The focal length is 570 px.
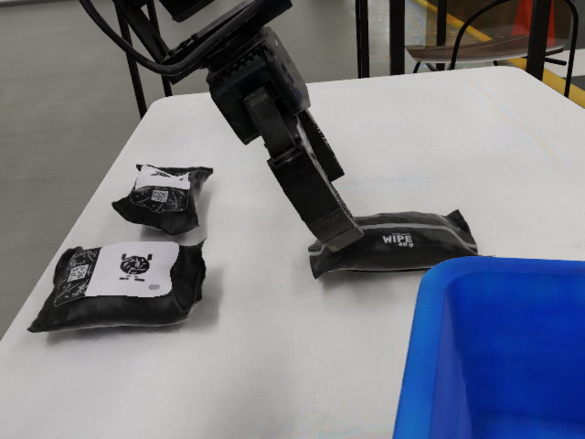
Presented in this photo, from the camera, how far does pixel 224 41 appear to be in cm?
37.0

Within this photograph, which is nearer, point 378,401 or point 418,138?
point 378,401

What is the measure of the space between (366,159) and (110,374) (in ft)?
1.30

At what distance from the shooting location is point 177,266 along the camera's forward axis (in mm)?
441

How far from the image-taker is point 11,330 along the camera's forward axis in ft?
1.43

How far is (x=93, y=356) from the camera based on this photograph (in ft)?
1.32

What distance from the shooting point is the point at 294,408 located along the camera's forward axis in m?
0.34

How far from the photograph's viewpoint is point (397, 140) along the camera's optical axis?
2.346 feet

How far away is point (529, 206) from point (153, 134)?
0.52 meters

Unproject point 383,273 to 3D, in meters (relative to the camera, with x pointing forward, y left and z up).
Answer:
(0.462, -0.074, -0.043)

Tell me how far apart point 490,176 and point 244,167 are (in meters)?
0.28

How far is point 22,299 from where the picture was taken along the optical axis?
182.4 centimetres

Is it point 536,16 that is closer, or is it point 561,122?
point 561,122

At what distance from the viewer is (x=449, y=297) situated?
246 millimetres

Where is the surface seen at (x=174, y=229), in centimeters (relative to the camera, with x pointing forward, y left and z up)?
(52.7, 11.0, -0.9)

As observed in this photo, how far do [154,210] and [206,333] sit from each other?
0.16m

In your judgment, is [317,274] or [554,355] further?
[317,274]
